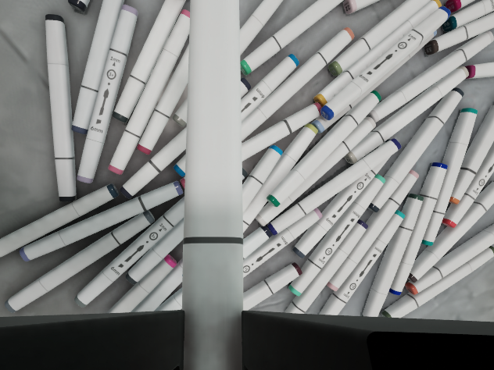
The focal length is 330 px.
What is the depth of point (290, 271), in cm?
34.0
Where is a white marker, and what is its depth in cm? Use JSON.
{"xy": [346, 225], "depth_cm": 34.1}
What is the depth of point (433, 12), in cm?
31.0
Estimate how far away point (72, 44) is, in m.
0.28
